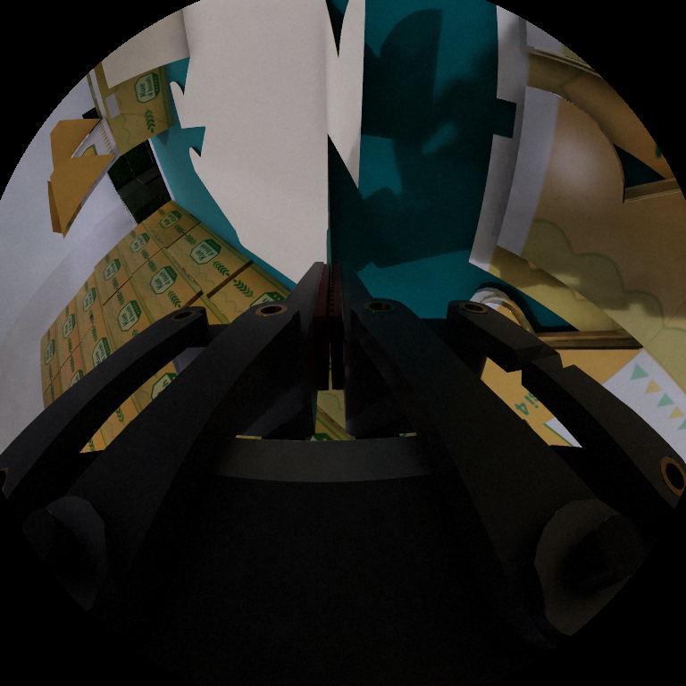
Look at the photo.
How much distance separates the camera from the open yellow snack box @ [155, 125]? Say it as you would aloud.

fourteen centimetres

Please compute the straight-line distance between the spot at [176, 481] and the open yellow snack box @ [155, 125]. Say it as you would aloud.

thirty-two centimetres

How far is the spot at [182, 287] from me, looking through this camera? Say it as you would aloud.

twenty-six centimetres

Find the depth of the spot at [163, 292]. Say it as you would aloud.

twenty-six centimetres

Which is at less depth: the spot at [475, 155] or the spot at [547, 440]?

the spot at [475, 155]

